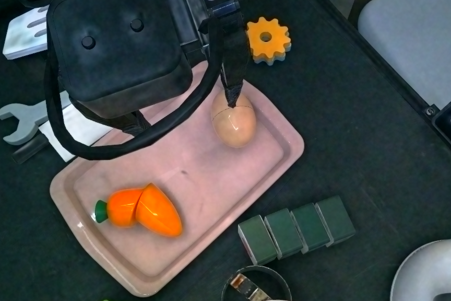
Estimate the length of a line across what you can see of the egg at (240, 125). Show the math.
Real size ≈ 4.0 cm
Endpoints: (216, 134), (256, 120)
Size in the image = √((256 − 216)² + (134 − 120)²) = 42 px
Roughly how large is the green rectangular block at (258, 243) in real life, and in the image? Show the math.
Real size ≈ 4.1 cm
Endpoints: (247, 219), (267, 262)
Size in the image = √((267 − 247)² + (262 − 219)²) = 47 px
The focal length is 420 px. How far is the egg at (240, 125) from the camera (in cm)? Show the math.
Depth = focal length × real size / size in the image = 420 × 4.0 / 42 = 40.0 cm
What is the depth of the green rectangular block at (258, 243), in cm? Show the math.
Depth = focal length × real size / size in the image = 420 × 4.1 / 47 = 36.6 cm
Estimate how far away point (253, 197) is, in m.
0.394
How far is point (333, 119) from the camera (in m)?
0.440
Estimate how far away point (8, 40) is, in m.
0.238
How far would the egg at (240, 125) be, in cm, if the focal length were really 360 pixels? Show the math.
Depth = focal length × real size / size in the image = 360 × 4.0 / 42 = 34.3 cm
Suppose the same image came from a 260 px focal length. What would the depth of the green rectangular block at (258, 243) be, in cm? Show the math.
Depth = focal length × real size / size in the image = 260 × 4.1 / 47 = 22.7 cm
